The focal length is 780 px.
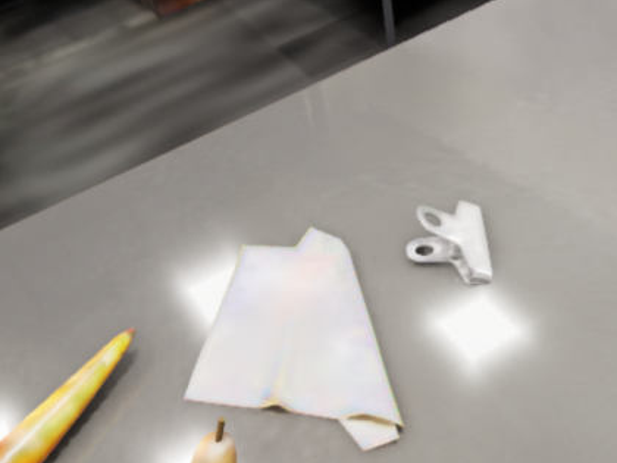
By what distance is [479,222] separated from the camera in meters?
0.66

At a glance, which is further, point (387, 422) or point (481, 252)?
point (481, 252)

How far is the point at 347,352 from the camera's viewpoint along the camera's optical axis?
0.59 m

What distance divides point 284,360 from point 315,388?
3.4cm

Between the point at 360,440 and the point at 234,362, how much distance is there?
127 mm

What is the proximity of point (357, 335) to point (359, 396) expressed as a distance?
0.186ft

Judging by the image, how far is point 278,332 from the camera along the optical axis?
62.0 cm

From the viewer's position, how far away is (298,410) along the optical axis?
56.6 centimetres

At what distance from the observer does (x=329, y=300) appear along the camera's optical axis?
24.93 inches

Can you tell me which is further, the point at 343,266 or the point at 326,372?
the point at 343,266

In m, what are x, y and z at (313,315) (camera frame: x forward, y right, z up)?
(0.626, 0.004, -0.068)

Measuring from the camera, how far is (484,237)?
25.41 inches

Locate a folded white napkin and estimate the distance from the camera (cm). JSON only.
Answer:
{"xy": [275, 312], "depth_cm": 63.8}

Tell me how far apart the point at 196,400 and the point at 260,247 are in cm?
16.4

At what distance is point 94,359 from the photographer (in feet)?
1.96

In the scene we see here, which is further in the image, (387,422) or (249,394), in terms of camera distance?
(249,394)

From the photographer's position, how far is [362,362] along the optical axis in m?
0.58

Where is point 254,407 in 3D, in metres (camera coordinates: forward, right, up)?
(0.575, -0.040, -0.132)
